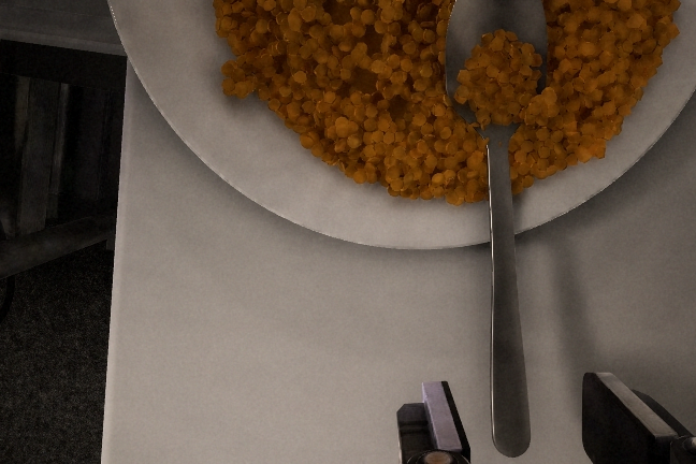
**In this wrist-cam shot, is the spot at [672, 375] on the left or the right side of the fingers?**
Right

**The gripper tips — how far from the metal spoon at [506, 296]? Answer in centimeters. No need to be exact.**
About 4 centimeters

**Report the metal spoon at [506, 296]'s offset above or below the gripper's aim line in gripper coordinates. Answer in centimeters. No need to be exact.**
2 centimeters up

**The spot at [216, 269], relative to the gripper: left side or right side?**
Left

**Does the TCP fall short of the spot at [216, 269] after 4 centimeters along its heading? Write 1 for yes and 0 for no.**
1

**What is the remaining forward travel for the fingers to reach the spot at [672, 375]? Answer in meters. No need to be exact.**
About 0.06 meters

